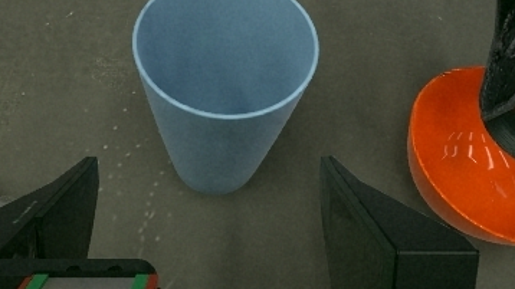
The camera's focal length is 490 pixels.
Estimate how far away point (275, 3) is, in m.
0.249
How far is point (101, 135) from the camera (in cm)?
33.0
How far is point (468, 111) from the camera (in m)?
0.331
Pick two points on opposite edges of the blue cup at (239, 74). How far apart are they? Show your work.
True size: about 8.2 cm
Edge pixels: (149, 104), (319, 48)
Apparent size = sqrt((319 - 149)^2 + (104 - 48)^2) = 179 px
